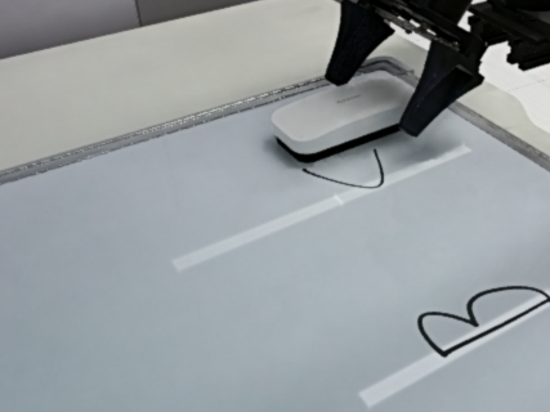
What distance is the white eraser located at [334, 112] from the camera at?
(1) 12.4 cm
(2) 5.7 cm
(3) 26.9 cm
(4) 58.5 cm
4
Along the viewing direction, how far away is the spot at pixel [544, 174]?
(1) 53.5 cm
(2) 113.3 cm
1
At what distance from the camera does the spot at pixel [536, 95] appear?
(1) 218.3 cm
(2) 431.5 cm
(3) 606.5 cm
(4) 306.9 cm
1
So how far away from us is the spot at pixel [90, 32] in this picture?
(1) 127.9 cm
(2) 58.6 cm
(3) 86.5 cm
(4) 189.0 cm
3
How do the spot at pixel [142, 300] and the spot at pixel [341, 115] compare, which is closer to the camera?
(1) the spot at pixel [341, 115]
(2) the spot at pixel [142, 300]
2
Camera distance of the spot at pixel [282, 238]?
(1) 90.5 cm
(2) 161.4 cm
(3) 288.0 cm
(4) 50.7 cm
4
